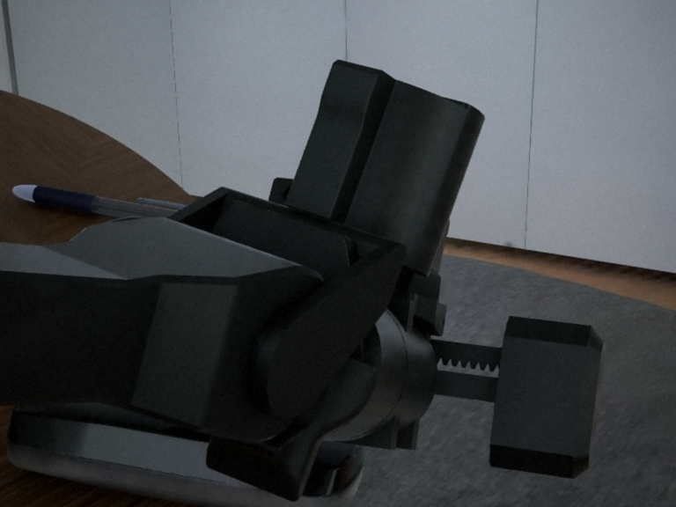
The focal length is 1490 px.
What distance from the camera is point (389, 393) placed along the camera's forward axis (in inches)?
20.79

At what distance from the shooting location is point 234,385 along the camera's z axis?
0.436 metres

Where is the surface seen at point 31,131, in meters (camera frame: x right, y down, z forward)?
(-0.210, -0.083, 1.016)

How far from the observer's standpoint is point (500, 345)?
1702mm

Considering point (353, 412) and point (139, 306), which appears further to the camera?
point (353, 412)

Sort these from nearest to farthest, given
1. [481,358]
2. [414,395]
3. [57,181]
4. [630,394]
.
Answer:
1. [414,395]
2. [481,358]
3. [57,181]
4. [630,394]

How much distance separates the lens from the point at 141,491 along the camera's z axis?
65.1 centimetres

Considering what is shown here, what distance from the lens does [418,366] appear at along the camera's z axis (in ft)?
1.869

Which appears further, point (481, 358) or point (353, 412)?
point (481, 358)

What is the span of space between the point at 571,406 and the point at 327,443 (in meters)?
0.118

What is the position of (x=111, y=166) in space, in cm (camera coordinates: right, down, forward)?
(-14.7, -5.6, 96.4)

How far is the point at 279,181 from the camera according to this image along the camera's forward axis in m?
0.600

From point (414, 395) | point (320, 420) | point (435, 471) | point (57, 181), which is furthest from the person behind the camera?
point (435, 471)

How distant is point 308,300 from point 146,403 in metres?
0.061

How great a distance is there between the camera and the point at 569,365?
1.933 feet

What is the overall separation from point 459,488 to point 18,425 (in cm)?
83.6

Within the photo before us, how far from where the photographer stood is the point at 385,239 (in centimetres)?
48.2

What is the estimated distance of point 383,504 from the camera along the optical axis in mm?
1419

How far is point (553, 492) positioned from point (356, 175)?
100.0cm

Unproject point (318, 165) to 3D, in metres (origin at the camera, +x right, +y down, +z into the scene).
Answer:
(-0.007, -0.030, 0.500)

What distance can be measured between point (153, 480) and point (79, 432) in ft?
0.132

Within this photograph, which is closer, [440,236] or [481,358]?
[440,236]

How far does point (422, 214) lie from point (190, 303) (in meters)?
0.118
